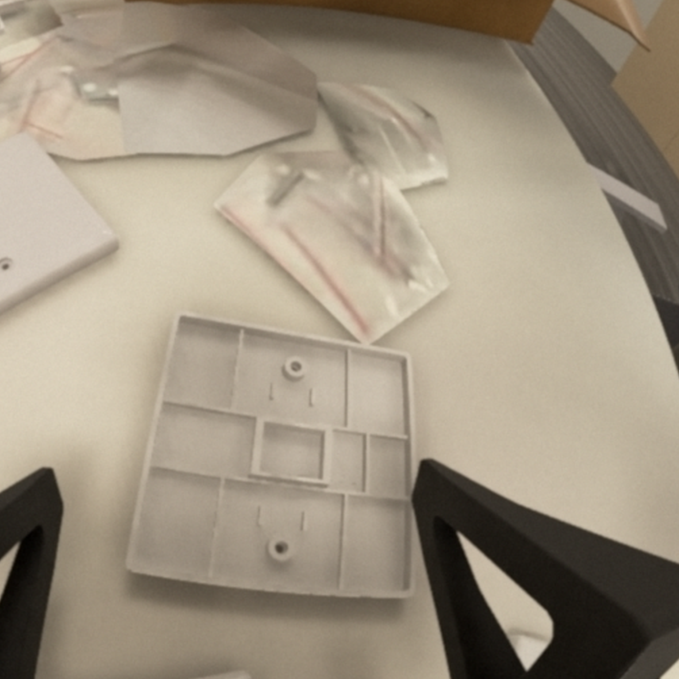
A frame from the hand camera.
How much is the distance from the white faceplate located at (x=310, y=468) to the spot at (x=87, y=39)? Report lengths in centimeters.

roughly 28.4 centimetres

which is nearer, the spot at (x=35, y=595) or the spot at (x=45, y=259)

Going with the spot at (x=35, y=595).

Compared to the white faceplate located at (x=310, y=468), how much farther from the lens is the spot at (x=221, y=57)? Report lengths in centimeters.

Close to 10.1 centimetres.

I'd like to know the distance between the spot at (x=506, y=548) and the spot at (x=317, y=432). Report lengths in centimeters.

They're about 9.1 centimetres apart.

Depth of the spot at (x=506, y=548) from the viewer? Report lengths in centimeters.

Somewhere near 8.0 centimetres.

